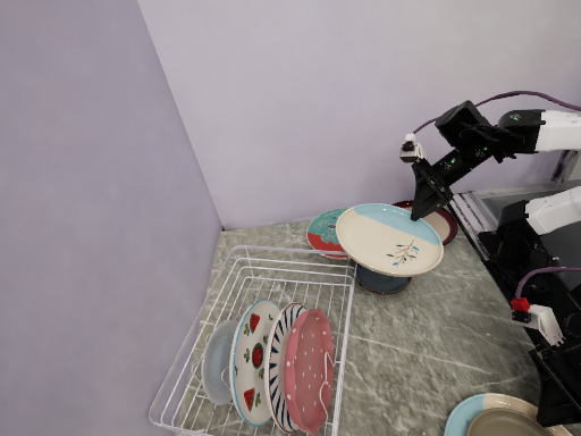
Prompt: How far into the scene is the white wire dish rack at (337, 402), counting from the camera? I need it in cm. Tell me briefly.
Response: 53.5 centimetres, roughly.

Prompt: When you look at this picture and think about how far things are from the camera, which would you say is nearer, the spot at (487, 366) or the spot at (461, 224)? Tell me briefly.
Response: The spot at (487, 366) is nearer.

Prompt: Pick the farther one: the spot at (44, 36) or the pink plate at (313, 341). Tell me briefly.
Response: The pink plate at (313, 341) is the more distant one.

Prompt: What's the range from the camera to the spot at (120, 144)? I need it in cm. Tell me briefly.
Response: Roughly 56.2 centimetres from the viewpoint.

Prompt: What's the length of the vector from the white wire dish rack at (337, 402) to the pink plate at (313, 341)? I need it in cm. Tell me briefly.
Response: ~10.5 centimetres

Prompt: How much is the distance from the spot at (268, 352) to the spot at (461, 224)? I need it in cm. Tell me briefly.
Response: The distance is about 69.9 centimetres.

